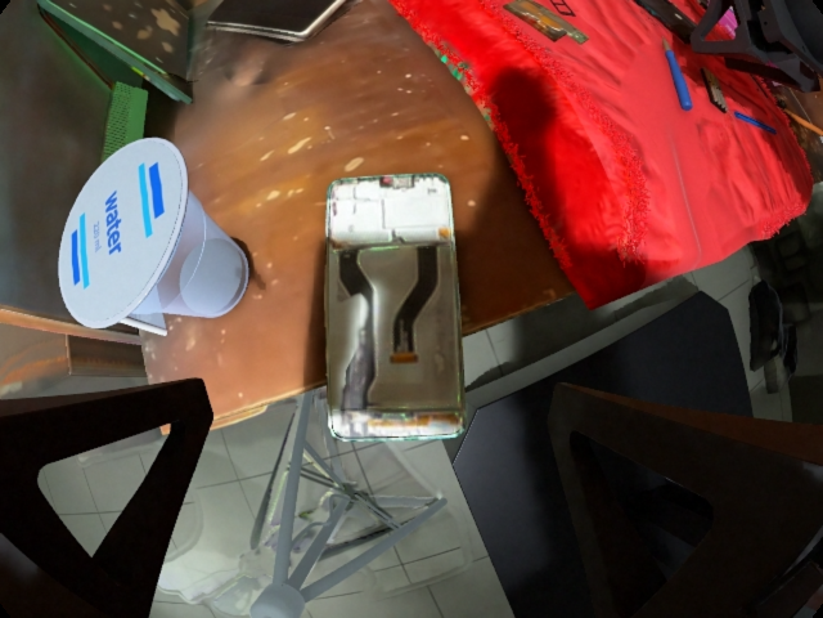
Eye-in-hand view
**If you want to line up with the sealed water cup seen at (192,262), is it a left or a right move?**
left

**Is the green comb seen at (140,95) left or right of the robot hand?**
left

**Please report the distance between the fingertips and the red cloth seen at (606,116). No need to be exact. Say it as you would aloud.**
twenty-two centimetres

**I need the offset from my fingertips to the circuit board seen at (544,23) along my own left/right, up/down and forward/back axes. No need to be exact. Say it as you would aloud.**
eleven centimetres right, twenty centimetres up and seventeen centimetres forward

**How far to the side of the end effector does the surface at (117,251) lie? No need to be exact. Say it as you would aloud.**
ten centimetres left

**How far to the side of the end effector does the surface at (300,173) lie? No need to be exact. Say it as you would aloud.**
six centimetres left

**What is the forward (approach-axis) distance from the jaw tips to the green comb seen at (140,95)? No need to be exact. Say it as you would aloud.**
eighteen centimetres

